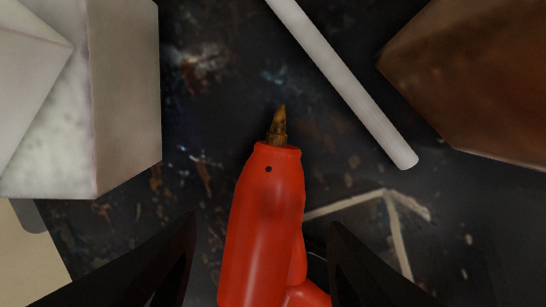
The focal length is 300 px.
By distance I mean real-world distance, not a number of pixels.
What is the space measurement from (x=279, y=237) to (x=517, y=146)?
0.093 metres

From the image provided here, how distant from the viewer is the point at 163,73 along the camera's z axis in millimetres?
149

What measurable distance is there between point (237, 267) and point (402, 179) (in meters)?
0.096

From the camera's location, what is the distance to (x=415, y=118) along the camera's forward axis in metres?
0.156

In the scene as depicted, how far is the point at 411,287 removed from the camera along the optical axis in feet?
0.227

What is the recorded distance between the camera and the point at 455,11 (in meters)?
0.097

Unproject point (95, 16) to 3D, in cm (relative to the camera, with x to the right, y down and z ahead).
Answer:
(-5.7, -4.4, 8.8)

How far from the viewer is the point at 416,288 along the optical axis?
0.069 metres

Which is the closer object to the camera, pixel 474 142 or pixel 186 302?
pixel 474 142

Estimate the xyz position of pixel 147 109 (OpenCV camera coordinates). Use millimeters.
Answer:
(-59, -21, 133)

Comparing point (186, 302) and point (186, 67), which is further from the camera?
point (186, 302)

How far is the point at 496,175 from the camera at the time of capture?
16.2 cm

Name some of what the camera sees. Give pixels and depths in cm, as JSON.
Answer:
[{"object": "white block", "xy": [78, 122], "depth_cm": 8.8}, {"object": "white glue stick", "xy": [305, 27], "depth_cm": 13.7}]

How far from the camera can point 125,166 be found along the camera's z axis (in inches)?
4.41

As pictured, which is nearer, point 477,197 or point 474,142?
point 474,142

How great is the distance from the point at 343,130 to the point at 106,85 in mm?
111

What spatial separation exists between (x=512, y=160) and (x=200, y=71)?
0.455 feet

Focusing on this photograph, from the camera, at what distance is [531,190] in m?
0.164
